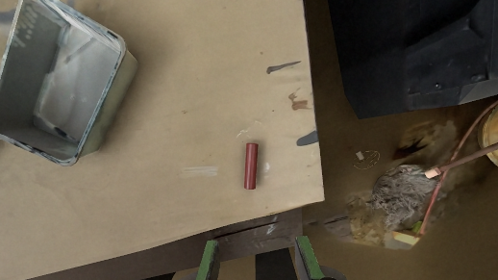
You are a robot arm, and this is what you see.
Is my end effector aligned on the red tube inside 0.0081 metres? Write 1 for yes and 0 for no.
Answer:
0
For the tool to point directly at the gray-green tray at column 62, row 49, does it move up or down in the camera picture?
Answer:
Up
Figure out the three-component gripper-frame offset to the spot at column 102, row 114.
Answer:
Left 0.200 metres, then up 0.087 metres, then forward 0.154 metres
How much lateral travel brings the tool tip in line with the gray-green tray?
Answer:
Left 0.266 metres
